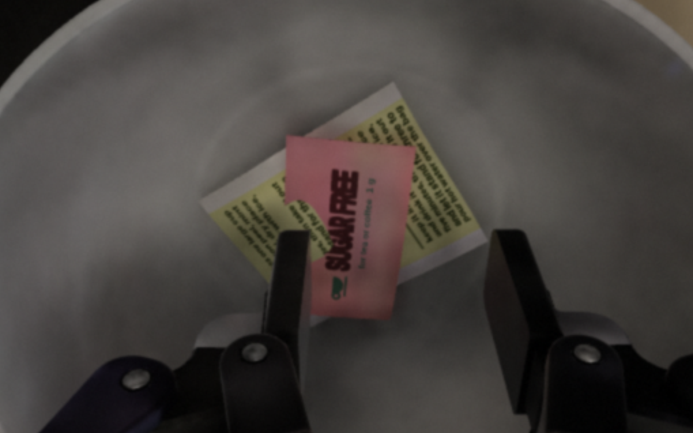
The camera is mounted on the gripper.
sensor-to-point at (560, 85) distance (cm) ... 15.9
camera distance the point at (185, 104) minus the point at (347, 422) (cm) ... -4.6
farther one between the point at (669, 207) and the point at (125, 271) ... point at (125, 271)
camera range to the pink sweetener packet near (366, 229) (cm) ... 18.8
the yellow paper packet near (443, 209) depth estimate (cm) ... 18.7
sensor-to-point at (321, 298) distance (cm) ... 20.3
